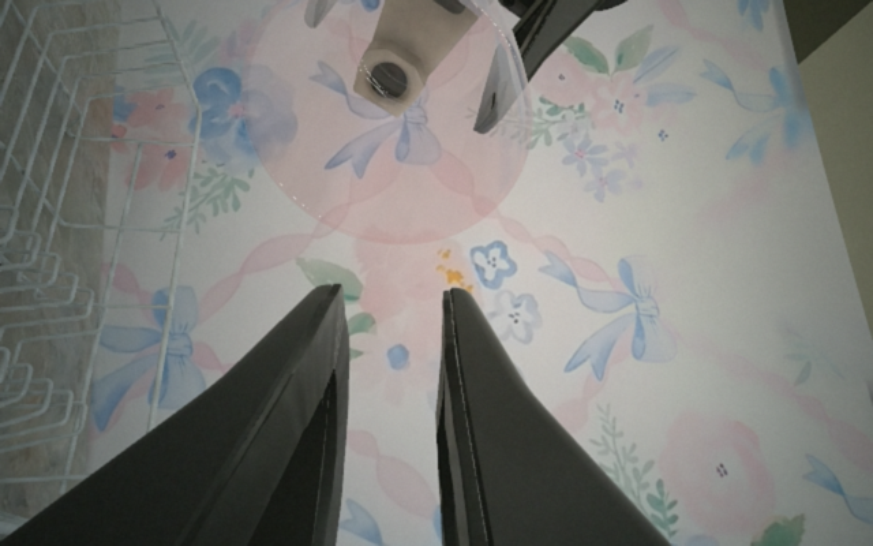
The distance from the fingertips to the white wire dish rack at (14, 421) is 14.9 in.
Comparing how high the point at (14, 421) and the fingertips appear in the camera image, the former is lower.
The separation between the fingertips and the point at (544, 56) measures 6.1 in.
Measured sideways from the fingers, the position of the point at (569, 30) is 2.3 in right.
